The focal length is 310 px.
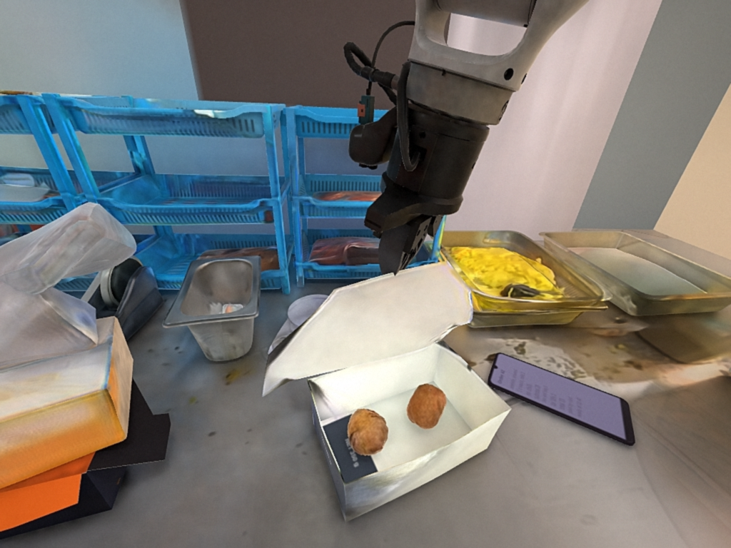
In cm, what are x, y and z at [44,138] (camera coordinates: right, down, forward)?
(-45.1, -19.0, 43.0)

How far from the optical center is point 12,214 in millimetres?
487

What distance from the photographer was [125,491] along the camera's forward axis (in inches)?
11.68

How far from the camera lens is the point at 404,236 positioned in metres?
0.266

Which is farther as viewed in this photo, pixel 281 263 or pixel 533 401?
pixel 281 263

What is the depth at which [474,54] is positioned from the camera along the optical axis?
0.608 ft

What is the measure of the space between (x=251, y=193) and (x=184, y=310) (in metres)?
0.349

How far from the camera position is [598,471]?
1.092 ft

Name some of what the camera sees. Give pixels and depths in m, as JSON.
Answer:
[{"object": "rectangular tray", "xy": [512, 240], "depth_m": 0.769}, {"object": "blue rack", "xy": [173, 258], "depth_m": 0.701}, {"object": "white food box", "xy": [394, 324], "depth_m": 0.336}, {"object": "phone", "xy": [547, 397], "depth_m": 0.409}, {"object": "small steel tub", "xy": [212, 297], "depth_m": 0.522}]

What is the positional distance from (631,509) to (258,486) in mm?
369

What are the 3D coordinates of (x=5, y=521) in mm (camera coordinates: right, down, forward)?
(-265, 183, 225)

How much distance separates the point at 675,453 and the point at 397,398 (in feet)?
1.062

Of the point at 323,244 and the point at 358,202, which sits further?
the point at 323,244

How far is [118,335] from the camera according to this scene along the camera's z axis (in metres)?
0.309

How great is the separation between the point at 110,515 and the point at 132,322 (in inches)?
11.16

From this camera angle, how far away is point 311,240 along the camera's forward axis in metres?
0.777

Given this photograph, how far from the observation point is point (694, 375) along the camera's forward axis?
462mm

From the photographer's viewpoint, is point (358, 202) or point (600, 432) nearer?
point (600, 432)
